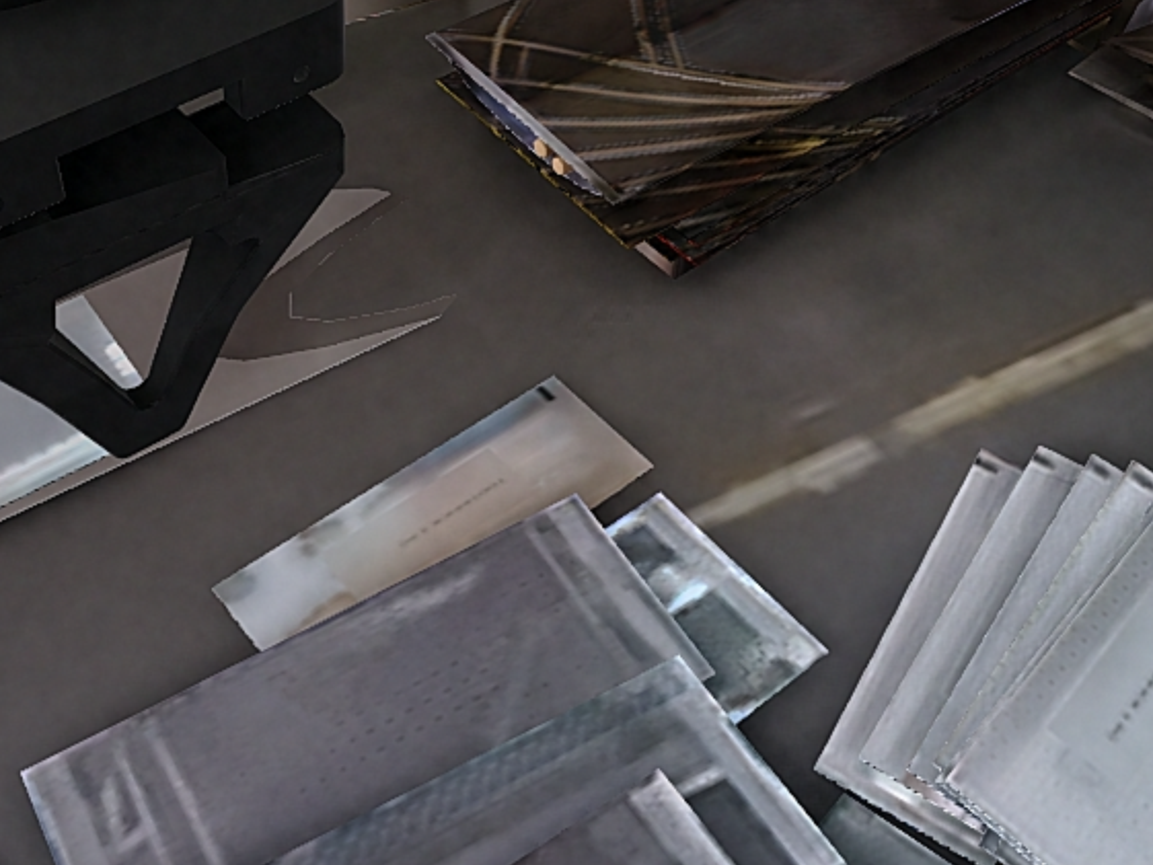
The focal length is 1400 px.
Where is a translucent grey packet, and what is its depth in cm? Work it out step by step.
Pixel: (222, 802)
Opposite edges: (47, 843), (647, 584)
Size in the image = sqrt((647 - 47)^2 + (843 - 584)^2) = 654 px
Real size: about 12.4 cm
Depth = focal length * real size / size in the image = 1400 * 12.4 / 654 = 26.5 cm
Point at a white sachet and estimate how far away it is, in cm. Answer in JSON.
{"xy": [993, 646], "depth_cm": 26.5}
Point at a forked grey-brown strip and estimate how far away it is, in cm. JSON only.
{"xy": [278, 352], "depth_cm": 33.5}
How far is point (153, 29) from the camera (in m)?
0.182
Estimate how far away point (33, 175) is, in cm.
17.4
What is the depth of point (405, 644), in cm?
27.5
